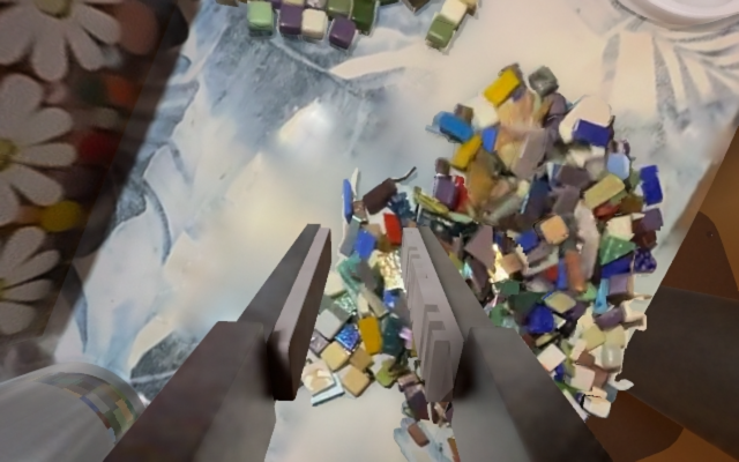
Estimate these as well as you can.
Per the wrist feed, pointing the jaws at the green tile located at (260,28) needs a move up.
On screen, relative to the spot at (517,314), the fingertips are higher.
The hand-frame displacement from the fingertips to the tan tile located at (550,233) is 91 mm right, 21 mm down and 60 mm forward.
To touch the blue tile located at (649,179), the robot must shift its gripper 156 mm right, 1 mm up and 87 mm forward.
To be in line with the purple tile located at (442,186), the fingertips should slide 39 mm right.
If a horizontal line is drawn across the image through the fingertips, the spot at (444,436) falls below it.
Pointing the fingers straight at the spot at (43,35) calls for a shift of 129 mm left and 63 mm up.
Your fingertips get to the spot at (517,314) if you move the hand 79 mm right, 65 mm down and 52 mm forward.
